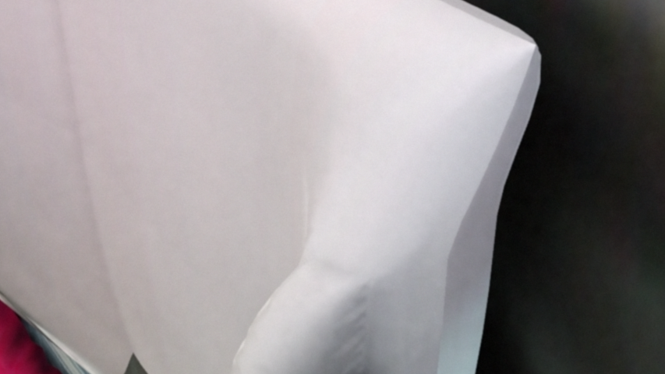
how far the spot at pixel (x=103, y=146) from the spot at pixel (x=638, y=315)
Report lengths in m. 0.145m.
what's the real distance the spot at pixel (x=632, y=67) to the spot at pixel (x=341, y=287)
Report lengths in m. 0.040m.
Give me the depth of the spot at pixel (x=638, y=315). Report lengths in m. 0.108m.
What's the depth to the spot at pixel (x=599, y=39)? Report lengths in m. 0.102m.
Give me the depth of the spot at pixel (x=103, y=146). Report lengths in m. 0.216m.
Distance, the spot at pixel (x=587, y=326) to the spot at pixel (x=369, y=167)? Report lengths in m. 0.039m.
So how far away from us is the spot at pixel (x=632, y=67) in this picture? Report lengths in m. 0.099m.
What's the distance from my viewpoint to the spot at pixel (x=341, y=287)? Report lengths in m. 0.101m.
